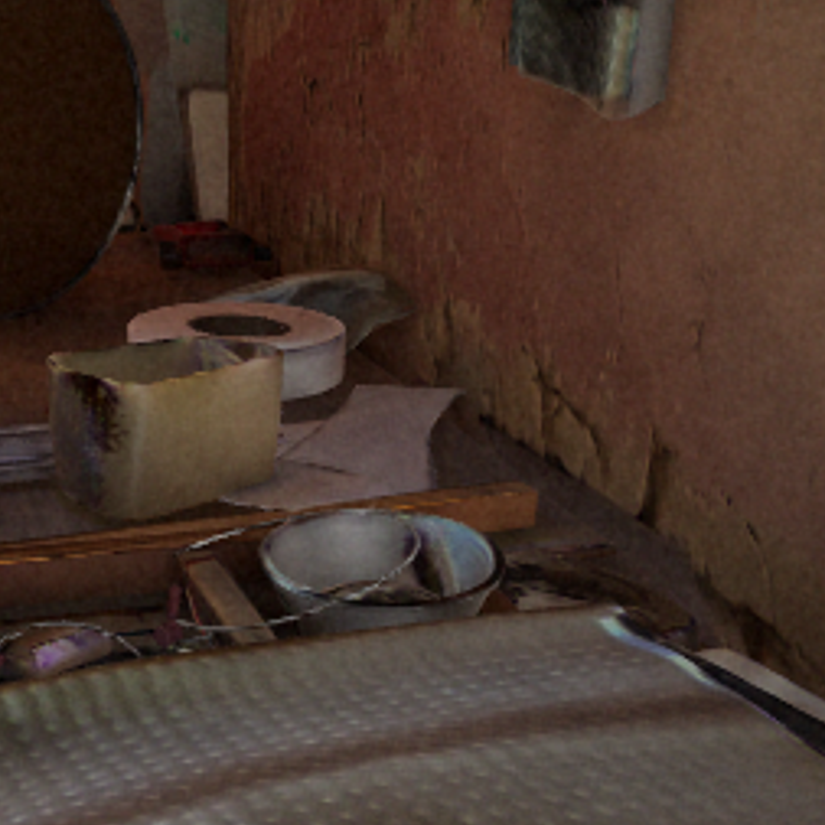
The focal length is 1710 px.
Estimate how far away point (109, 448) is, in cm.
126.6
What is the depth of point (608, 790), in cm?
73.9
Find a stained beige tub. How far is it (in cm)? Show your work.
Pixel: (223, 419)
Opposite edges: (52, 442), (279, 413)
Apparent span = √((279 - 52)² + (442 - 413)²) = 229 px
Real span ≈ 17.8 cm
Depth = focal length × real span / apparent span = 1710 × 17.8 / 229 = 132.9 cm
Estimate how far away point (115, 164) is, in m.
1.92
